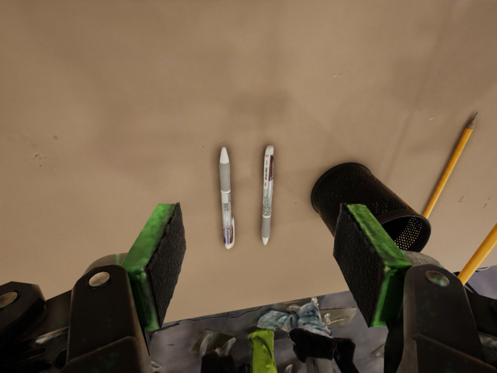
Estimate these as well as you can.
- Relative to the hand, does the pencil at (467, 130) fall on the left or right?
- right
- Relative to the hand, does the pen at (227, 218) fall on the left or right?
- left
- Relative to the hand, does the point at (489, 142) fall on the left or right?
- right
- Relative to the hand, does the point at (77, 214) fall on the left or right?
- left
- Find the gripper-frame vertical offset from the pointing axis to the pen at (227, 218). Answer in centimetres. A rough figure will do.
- 10 cm down
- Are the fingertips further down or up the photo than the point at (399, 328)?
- up
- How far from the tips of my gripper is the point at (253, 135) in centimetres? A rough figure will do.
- 16 cm
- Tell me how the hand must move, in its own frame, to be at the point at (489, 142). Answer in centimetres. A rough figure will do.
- 31 cm right, 3 cm down, 23 cm forward
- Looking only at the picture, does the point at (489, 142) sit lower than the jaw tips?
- no
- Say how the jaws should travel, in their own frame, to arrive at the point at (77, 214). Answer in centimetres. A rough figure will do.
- 19 cm left, 8 cm down, 14 cm forward
